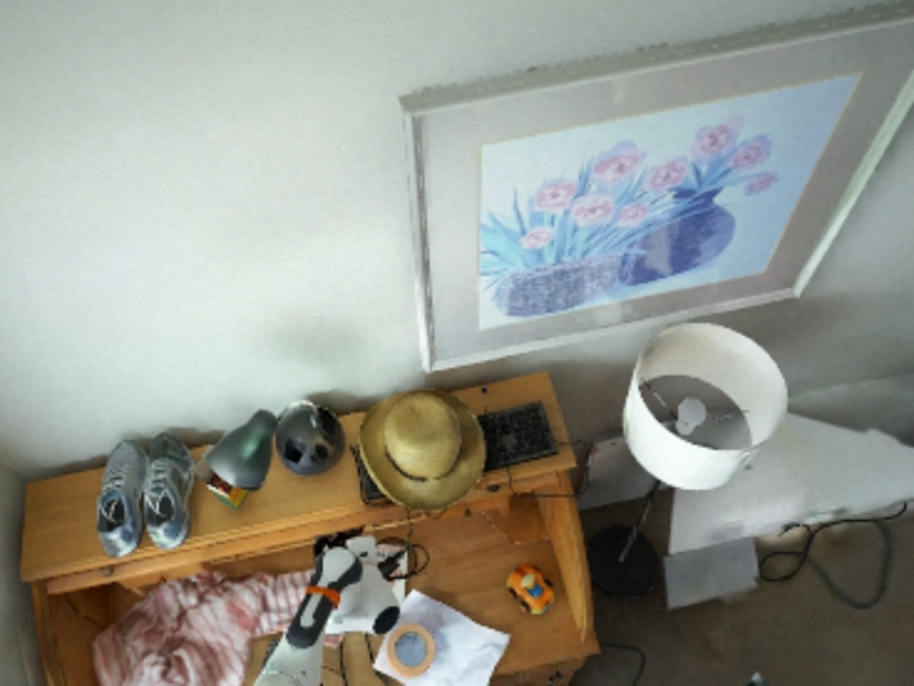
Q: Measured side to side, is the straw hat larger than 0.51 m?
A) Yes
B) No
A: B
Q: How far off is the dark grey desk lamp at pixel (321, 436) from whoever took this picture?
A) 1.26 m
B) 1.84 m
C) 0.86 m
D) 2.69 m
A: B
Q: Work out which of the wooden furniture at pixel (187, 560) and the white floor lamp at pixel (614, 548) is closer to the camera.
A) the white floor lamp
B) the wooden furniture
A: B
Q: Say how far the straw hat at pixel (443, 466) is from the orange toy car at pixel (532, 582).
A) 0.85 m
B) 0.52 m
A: B
